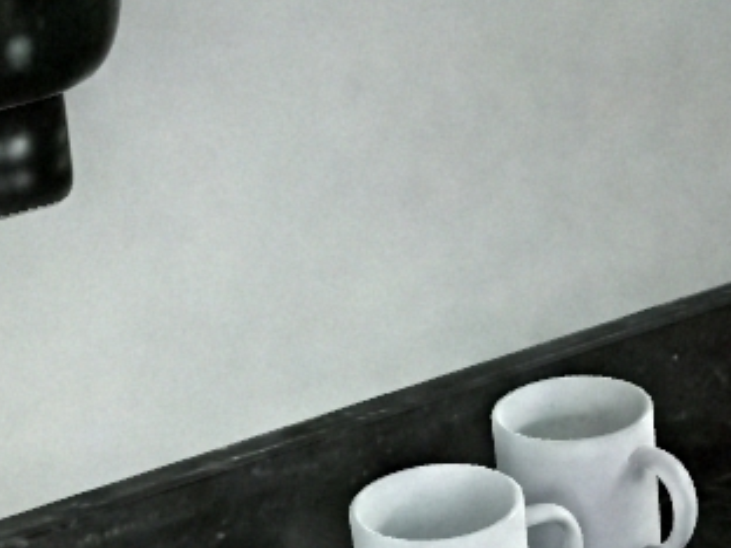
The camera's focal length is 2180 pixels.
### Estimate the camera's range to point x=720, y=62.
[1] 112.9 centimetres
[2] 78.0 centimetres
1

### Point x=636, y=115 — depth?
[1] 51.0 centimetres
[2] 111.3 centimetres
2

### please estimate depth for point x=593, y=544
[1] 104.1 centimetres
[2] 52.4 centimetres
1

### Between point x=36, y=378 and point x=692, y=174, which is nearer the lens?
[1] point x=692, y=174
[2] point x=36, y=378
2

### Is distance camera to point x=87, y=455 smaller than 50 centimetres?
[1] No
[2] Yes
1

